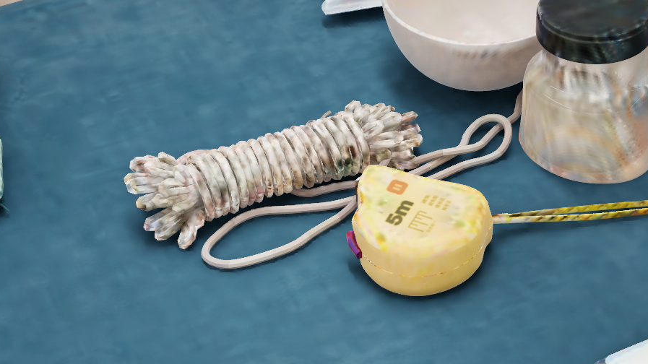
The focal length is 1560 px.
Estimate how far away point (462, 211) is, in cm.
82.7
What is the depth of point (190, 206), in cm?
85.3
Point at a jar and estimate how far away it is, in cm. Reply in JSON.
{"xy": [589, 105], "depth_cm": 86.2}
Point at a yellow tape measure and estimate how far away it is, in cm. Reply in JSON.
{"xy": [430, 223], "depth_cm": 82.0}
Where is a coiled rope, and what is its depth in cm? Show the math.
Location: (284, 155)
Endpoints: (139, 208), (421, 135)
Size in pixels = √((421 − 139)² + (208 − 135)²) = 291 px
True size ≈ 17.0 cm
Distance = focal length × true size / size in pixels = 1560 × 17.0 / 291 = 91.1 cm
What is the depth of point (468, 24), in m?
1.00
